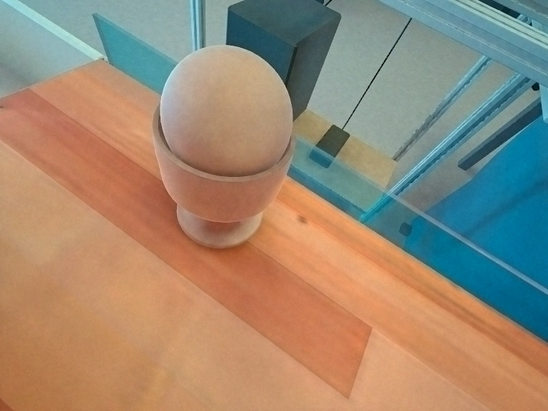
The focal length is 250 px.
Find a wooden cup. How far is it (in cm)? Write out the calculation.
Position in the image: (234, 211)
Edge pixels: (160, 170), (279, 190)
Size in pixels = sqrt((279 - 160)^2 + (190 - 170)^2) = 121 px
Actual size: about 3.9 cm
Depth = focal length * actual size / size in pixels = 250 * 3.9 / 121 = 8.1 cm
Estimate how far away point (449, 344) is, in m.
0.12
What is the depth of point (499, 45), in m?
0.20
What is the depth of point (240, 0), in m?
1.46
